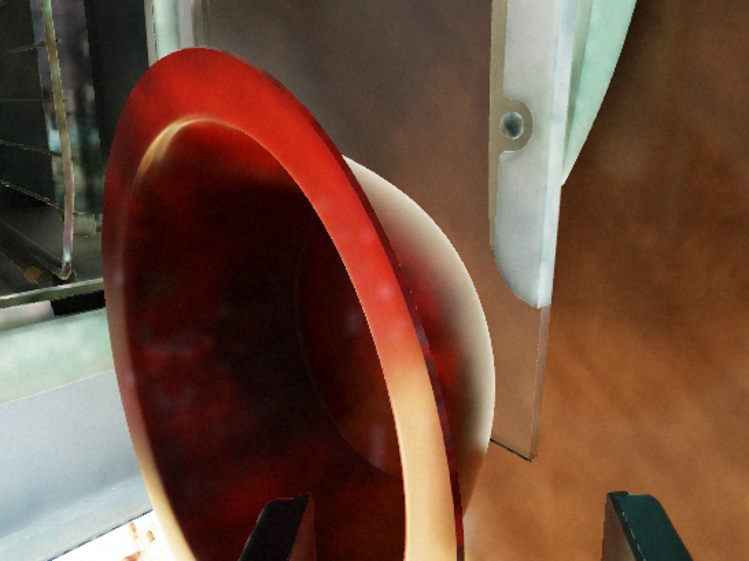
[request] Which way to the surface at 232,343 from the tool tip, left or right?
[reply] left
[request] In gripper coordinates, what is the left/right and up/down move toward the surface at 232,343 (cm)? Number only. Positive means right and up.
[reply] [-7.1, -1.1]
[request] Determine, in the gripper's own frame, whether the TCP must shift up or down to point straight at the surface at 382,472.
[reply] down
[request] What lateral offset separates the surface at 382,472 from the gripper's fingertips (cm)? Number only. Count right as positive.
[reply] -2.0
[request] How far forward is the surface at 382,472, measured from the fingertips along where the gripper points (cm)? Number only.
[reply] 7.2
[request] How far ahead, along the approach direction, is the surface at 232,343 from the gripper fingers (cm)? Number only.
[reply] 9.7
